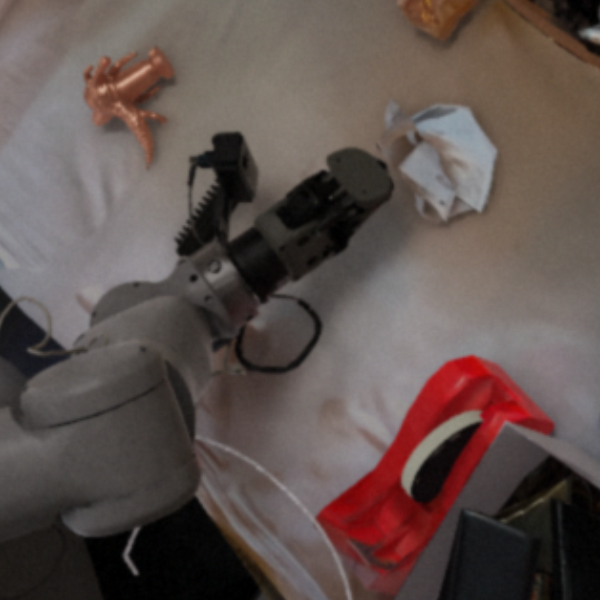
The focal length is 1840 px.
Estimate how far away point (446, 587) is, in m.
1.42
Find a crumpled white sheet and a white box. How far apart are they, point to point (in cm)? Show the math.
Crumpled white sheet: at (455, 140), depth ≈ 157.8 cm
White box: at (524, 448), depth ≈ 145.2 cm
Gap across the image ≈ 25.8 cm
Depth gap = 157.8 − 145.2 = 12.6 cm
Total distance = √(gap across the image² + depth gap²) = √(25.8² + 12.6²) = 28.7 cm
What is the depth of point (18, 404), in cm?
175.4
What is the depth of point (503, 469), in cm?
145.0
